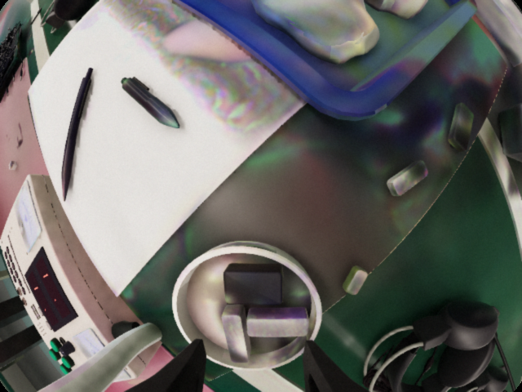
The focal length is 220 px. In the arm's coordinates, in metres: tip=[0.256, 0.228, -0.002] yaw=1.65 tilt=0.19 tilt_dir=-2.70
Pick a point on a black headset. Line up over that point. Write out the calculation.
Black headset: pixel (477, 318)
Where the gripper would land: (261, 298)
Error right in the image ≈ 0.233 m
Error up in the image ≈ -0.066 m
Image right, in the arm's axes = (cos(yaw), sin(yaw)) = (cos(1.65), sin(1.65)) = (-0.079, 0.997)
Image up, in the arm's axes = (-sin(yaw), cos(yaw)) = (-0.997, -0.079)
Move = error right × image right + error up × image up = 0.233 × (-0.079, 0.997) + (-0.066) × (-0.997, -0.079) = (0.047, 0.238) m
New position = tip + move = (0.256, 0.228) + (0.047, 0.238) = (0.303, 0.466) m
Length of the move = √(0.047² + 0.238²) = 0.243 m
Lined up before moving (within 0.02 m)? 0.243 ≥ 0.02, so no
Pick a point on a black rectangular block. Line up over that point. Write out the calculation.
Black rectangular block: pixel (249, 281)
Where the gripper would land: (261, 298)
Error right in the image ≈ -0.006 m
Error up in the image ≈ 0.020 m
Image right, in the arm's axes = (cos(yaw), sin(yaw)) = (cos(1.65), sin(1.65)) = (-0.079, 0.997)
Image up, in the arm's axes = (-sin(yaw), cos(yaw)) = (-0.997, -0.079)
Move = error right × image right + error up × image up = -0.006 × (-0.079, 0.997) + 0.020 × (-0.997, -0.079) = (-0.019, -0.008) m
New position = tip + move = (0.256, 0.228) + (-0.019, -0.008) = (0.237, 0.220) m
Length of the move = √((-0.019)² + (-0.008)²) = 0.021 m
Lined up before moving (within 0.02 m)? 0.021 ≥ 0.02, so no
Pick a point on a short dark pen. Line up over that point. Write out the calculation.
Short dark pen: pixel (161, 115)
Where the gripper would land: (261, 298)
Error right in the image ≈ -0.064 m
Error up in the image ≈ 0.118 m
Image right, in the arm's axes = (cos(yaw), sin(yaw)) = (cos(1.65), sin(1.65)) = (-0.079, 0.997)
Image up, in the arm's axes = (-sin(yaw), cos(yaw)) = (-0.997, -0.079)
Move = error right × image right + error up × image up = -0.064 × (-0.079, 0.997) + 0.118 × (-0.997, -0.079) = (-0.113, -0.073) m
New position = tip + move = (0.256, 0.228) + (-0.113, -0.073) = (0.143, 0.155) m
Length of the move = √((-0.113)² + (-0.073)²) = 0.135 m
Lined up before moving (within 0.02 m)? 0.135 ≥ 0.02, so no
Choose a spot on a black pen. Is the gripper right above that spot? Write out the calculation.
Black pen: pixel (79, 104)
Where the gripper would land: (261, 298)
Error right in the image ≈ -0.159 m
Error up in the image ≈ 0.147 m
Image right, in the arm's axes = (cos(yaw), sin(yaw)) = (cos(1.65), sin(1.65)) = (-0.079, 0.997)
Image up, in the arm's axes = (-sin(yaw), cos(yaw)) = (-0.997, -0.079)
Move = error right × image right + error up × image up = -0.159 × (-0.079, 0.997) + 0.147 × (-0.997, -0.079) = (-0.134, -0.170) m
New position = tip + move = (0.256, 0.228) + (-0.134, -0.170) = (0.122, 0.058) m
Length of the move = √((-0.134)² + (-0.170)²) = 0.216 m
Lined up (within 0.02 m)? 0.216 ≥ 0.02, so no
